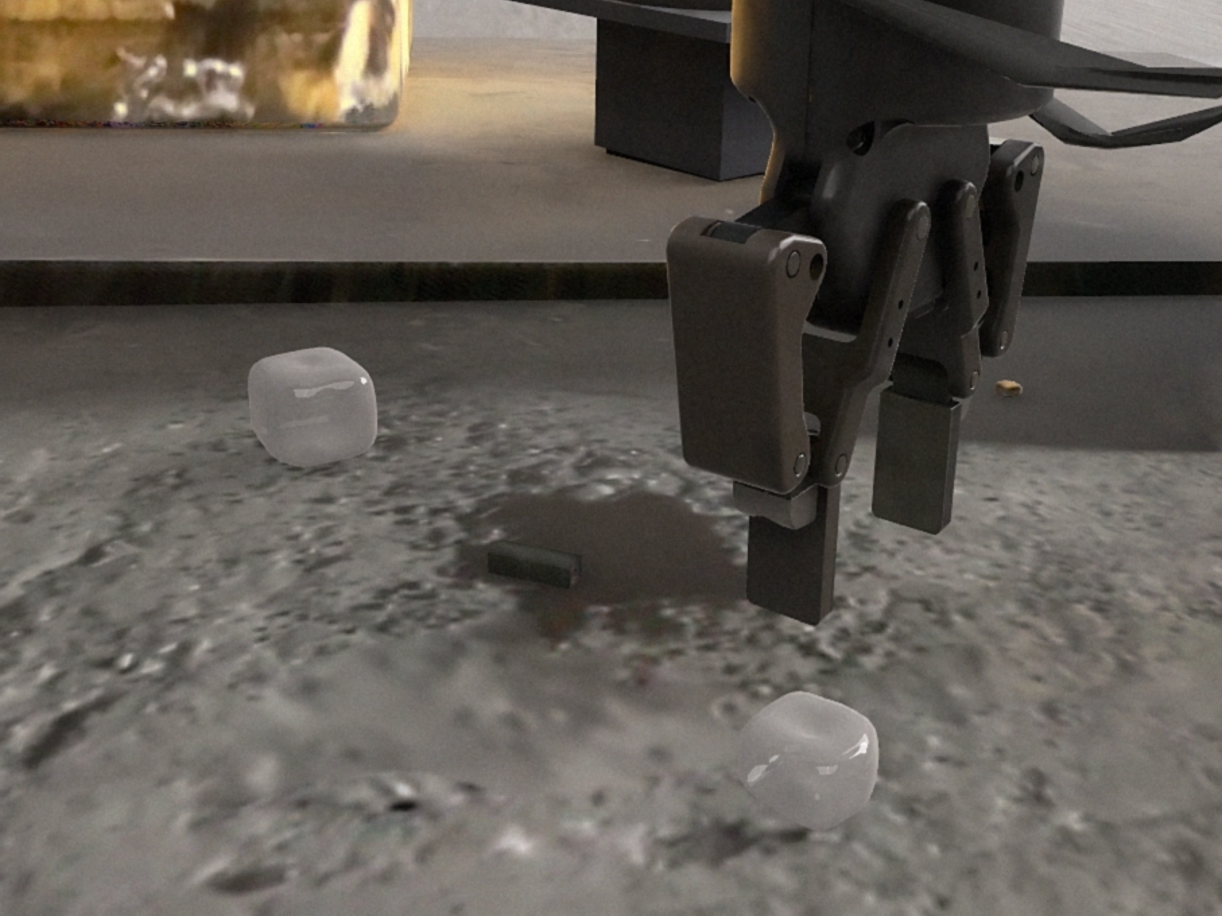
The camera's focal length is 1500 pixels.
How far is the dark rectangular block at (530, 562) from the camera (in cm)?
53.7
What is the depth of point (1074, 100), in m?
1.451
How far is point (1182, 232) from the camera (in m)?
0.948
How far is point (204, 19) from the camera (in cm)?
108.4
